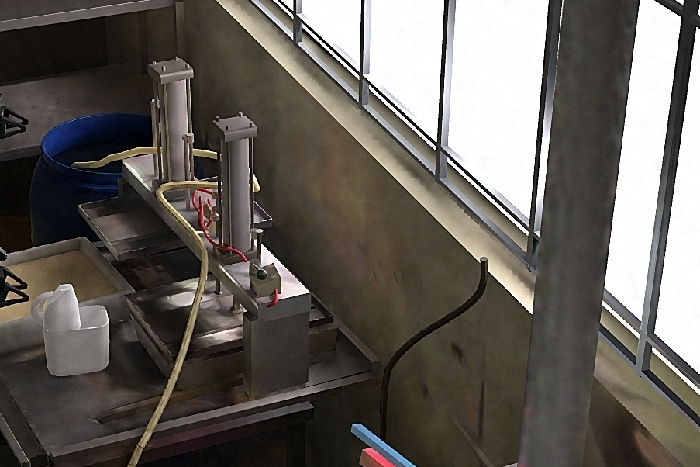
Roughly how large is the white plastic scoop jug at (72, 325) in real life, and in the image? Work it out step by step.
Real span ~ 25.2 cm
Endpoints: (60, 285), (87, 373)
Span in pixels = sqrt((87 - 60)**2 + (373 - 285)**2) = 92 px
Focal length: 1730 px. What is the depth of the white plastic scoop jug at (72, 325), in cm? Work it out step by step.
Depth = focal length * real span / span in pixels = 1730 * 25.2 / 92 = 473.9 cm
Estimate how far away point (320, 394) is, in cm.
454.5
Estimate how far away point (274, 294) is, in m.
4.366
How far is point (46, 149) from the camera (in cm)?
548.5
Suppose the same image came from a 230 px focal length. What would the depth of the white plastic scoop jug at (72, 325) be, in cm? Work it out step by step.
Depth = focal length * real span / span in pixels = 230 * 25.2 / 92 = 63.0 cm
